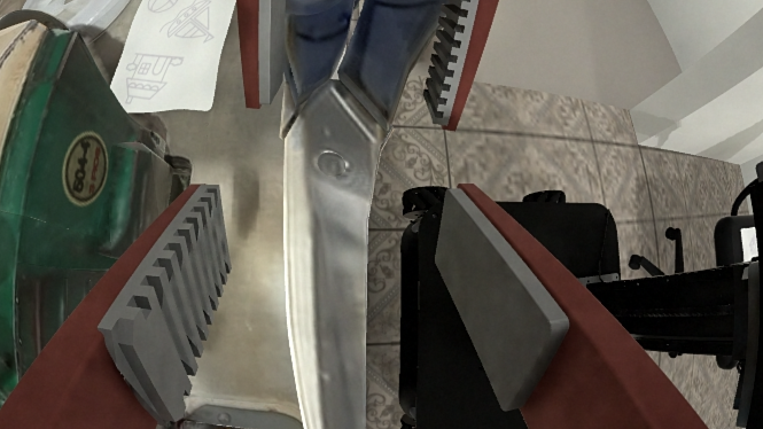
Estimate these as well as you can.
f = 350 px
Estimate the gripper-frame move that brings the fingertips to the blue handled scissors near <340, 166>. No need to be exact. Right 0 cm / up 1 cm / forward 2 cm
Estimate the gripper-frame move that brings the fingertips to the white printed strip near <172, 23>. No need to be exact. Left 13 cm / up 7 cm / forward 22 cm
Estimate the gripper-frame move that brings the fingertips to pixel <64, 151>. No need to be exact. Left 10 cm / up 1 cm / forward 5 cm
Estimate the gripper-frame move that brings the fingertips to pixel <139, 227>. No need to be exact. Left 9 cm / down 4 cm / forward 7 cm
